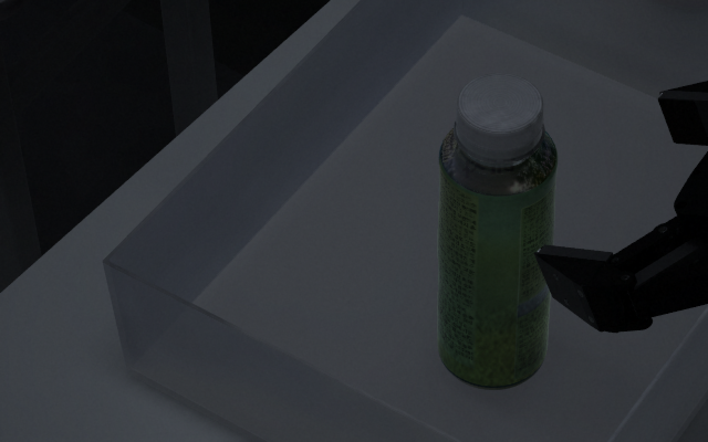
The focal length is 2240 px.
> Estimate the camera's range to the white capped bottle near (x=477, y=316).
Around 109.3cm.
> Please tell me the depth of point (x=698, y=422) as seen from the camera.
112.8cm.
> Estimate the distance between the camera and point (x=154, y=71).
Depth: 242.7cm.
> How far away does point (x=60, y=425) sit from the point where this was shot?
Depth: 113.7cm.
